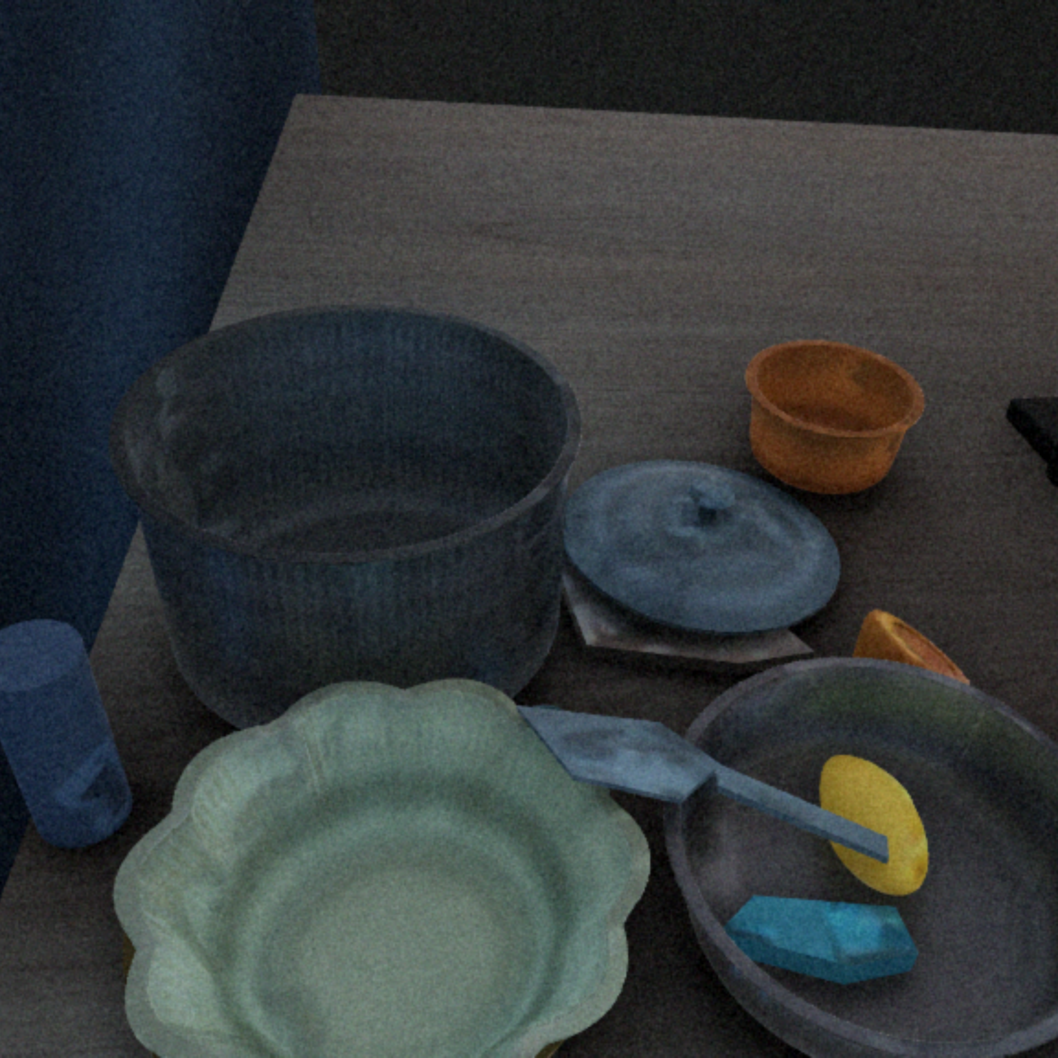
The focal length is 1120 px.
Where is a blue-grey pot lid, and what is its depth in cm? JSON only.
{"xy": [684, 557], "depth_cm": 35.4}
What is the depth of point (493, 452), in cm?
36.0
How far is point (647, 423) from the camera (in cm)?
43.9
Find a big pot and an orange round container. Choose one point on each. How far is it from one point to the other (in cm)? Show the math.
Big pot: at (311, 474), depth ~ 36.8 cm
Orange round container: at (816, 439), depth ~ 39.2 cm
Offset across the image ~ 17.0 cm
Depth offset = 39.2 - 36.8 = 2.4 cm
Straight-line distance = sqrt(offset across the image**2 + depth offset**2) = sqrt(17.0**2 + 2.4**2) = 17.2 cm
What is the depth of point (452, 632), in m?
0.281
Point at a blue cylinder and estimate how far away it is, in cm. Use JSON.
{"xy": [41, 715], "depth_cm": 24.3}
